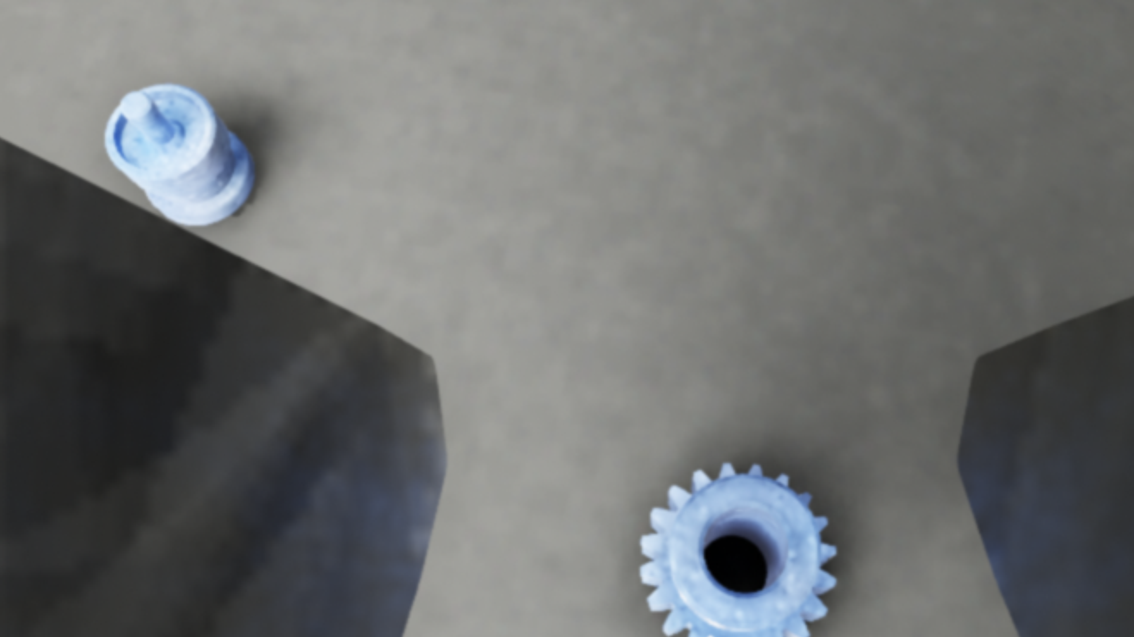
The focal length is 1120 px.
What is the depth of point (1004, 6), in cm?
16.4
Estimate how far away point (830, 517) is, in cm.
13.9
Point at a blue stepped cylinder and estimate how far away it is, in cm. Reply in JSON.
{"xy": [195, 150], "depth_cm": 14.0}
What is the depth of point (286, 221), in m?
0.152
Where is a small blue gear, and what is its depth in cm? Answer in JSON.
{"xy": [696, 587], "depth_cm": 11.6}
